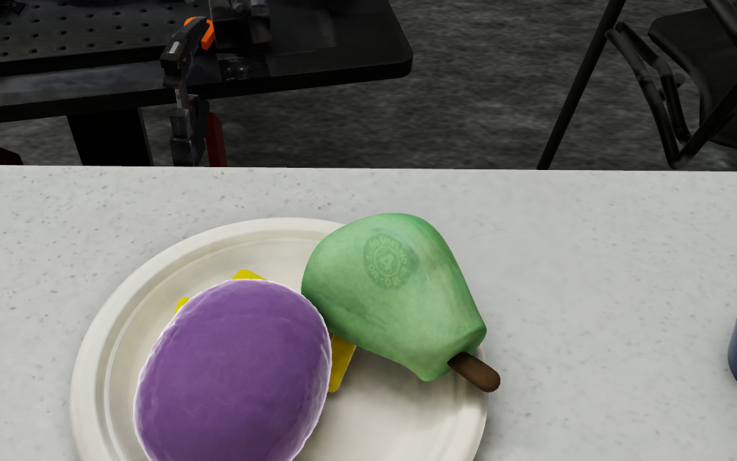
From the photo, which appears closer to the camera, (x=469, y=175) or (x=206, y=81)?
(x=469, y=175)

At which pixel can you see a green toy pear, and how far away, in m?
(427, 311), 0.294 m

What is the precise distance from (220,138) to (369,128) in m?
0.979

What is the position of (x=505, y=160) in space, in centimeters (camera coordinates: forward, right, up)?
(171.0, 31.8, 16.1)

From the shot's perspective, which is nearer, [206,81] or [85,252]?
[85,252]

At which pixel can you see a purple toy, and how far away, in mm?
(268, 367), 273 mm

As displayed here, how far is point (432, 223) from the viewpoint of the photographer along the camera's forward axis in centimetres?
40.5

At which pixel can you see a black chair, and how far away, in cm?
(712,64), 123.7 cm

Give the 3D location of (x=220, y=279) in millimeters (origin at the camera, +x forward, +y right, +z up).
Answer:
(367, -74, -24)

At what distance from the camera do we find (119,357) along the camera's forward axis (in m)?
0.326

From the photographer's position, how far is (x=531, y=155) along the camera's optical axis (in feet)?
5.663

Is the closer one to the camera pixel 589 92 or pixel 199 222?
pixel 199 222

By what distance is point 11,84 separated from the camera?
2.215 ft

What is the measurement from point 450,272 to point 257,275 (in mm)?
104

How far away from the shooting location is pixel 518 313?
1.209ft

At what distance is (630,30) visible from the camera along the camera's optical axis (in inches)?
48.69

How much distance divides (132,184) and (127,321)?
4.15 inches

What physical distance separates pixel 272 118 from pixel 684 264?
1463 mm

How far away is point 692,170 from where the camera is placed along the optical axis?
171.5 cm

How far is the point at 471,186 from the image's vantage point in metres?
0.425
